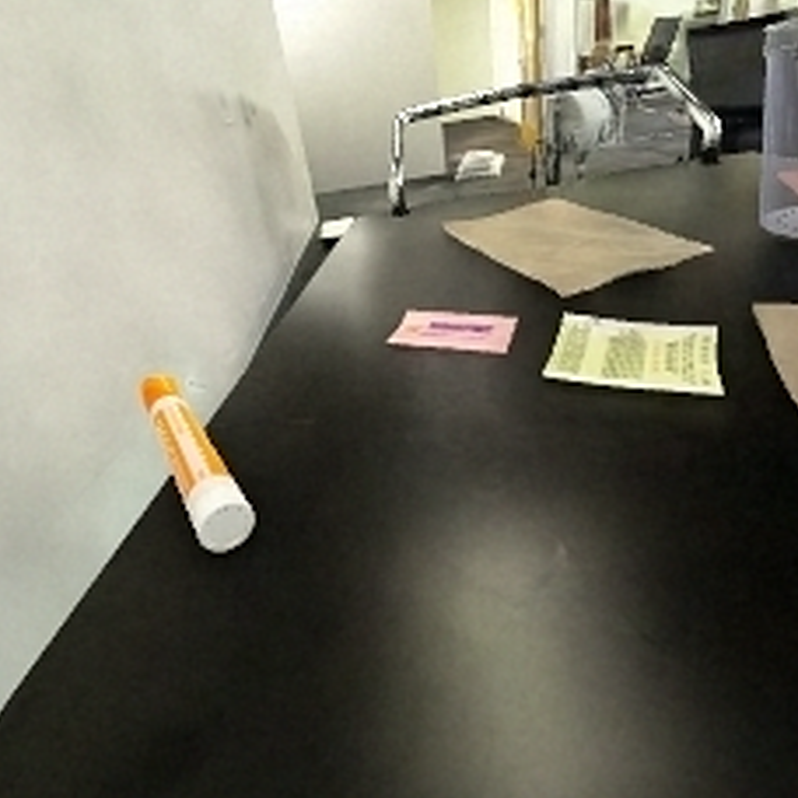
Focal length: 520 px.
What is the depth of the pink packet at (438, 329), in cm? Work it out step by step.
Actual size ≈ 6.0 cm
Edge pixels: (399, 326), (510, 335)
Size in pixels = √((510 - 399)² + (335 - 326)²) = 111 px
Depth = focal length · actual size / size in pixels = 520 · 6.0 / 111 = 28.1 cm
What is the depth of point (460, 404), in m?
0.221
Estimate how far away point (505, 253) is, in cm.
35.8
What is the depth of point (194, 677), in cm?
13.7
